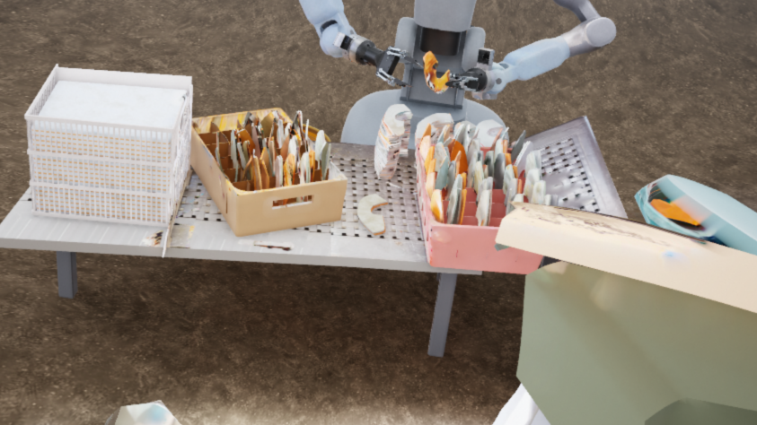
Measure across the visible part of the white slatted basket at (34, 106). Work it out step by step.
Physical span ≈ 44.4 cm
Edge pixels: (27, 152), (190, 168)
Apparent span = √((190 − 27)² + (168 − 152)²) = 164 px
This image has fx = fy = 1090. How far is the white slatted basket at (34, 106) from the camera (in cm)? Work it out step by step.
Distance from the camera = focal length × physical span / apparent span = 1090 × 44.4 / 164 = 295.1 cm
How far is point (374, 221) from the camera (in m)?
2.883
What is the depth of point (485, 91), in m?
3.101
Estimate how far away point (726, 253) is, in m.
2.426
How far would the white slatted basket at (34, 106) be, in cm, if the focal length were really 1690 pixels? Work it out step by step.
Distance from the camera = focal length × physical span / apparent span = 1690 × 44.4 / 164 = 457.5 cm
